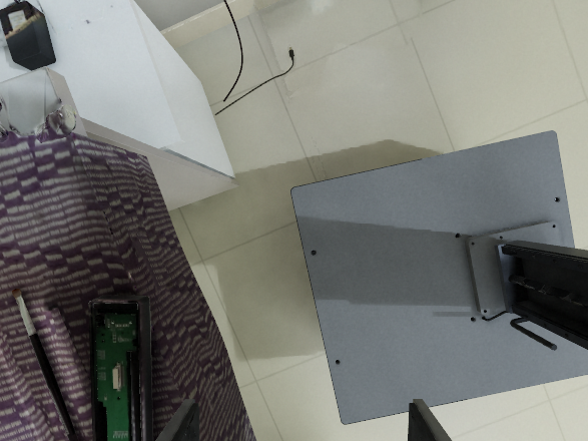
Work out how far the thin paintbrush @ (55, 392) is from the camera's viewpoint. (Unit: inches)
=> 8.7
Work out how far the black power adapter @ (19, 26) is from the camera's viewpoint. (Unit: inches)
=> 16.9
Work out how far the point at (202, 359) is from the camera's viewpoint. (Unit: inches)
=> 10.6
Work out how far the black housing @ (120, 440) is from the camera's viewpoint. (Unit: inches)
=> 8.3
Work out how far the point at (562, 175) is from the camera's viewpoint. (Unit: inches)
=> 22.9
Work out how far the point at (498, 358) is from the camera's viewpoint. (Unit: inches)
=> 23.7
